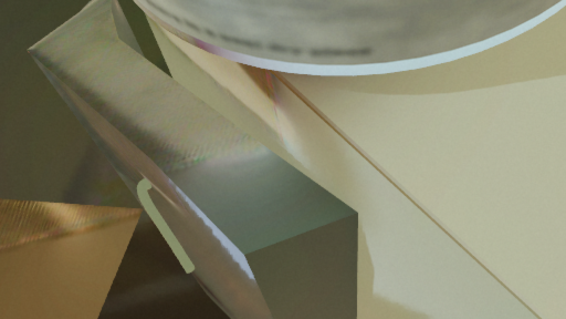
**What is the depth value of the spot at column 159, row 10? Reply in plain English.**
The camera is separated from the spot at column 159, row 10 by 26.0 centimetres.

**What's the difference between how far the spot at column 125, row 82 is and how far the spot at column 310, row 22 is from the camera? Reply in plain English.**
From the viewpoint, the spot at column 125, row 82 is farther than the spot at column 310, row 22 by approximately 17.5 centimetres.

**Could you estimate how far the grey-green container at column 299, row 248 is from the camera? Reply in plain English.**
The grey-green container at column 299, row 248 lies at roughly 32.4 centimetres from the camera.

**how far is it the grey-green container at column 299, row 248 to the spot at column 159, row 10
Reply in plain English.**
As the crow flies, the grey-green container at column 299, row 248 to the spot at column 159, row 10 is 15.4 centimetres.

**Measure how much further back the spot at column 195, row 202 is relative to the spot at column 454, row 6. Reply in plain English.**
Subtracting the depth of the spot at column 454, row 6 from that of the spot at column 195, row 202 gives 11.5 centimetres.

**The spot at column 454, row 6 is how far from the spot at column 310, row 22? Reply in plain English.**
The spot at column 310, row 22 and the spot at column 454, row 6 are 5.6 centimetres apart.

**Tell me the distance from the viewpoint to the spot at column 321, row 187. Reply in plain English.**
The distance between the lens and the spot at column 321, row 187 is 32.2 centimetres.

**distance from camera to the spot at column 450, row 29? Reply in plain English.**
Relative to the camera, the spot at column 450, row 29 sits at a depth of 22.4 centimetres.

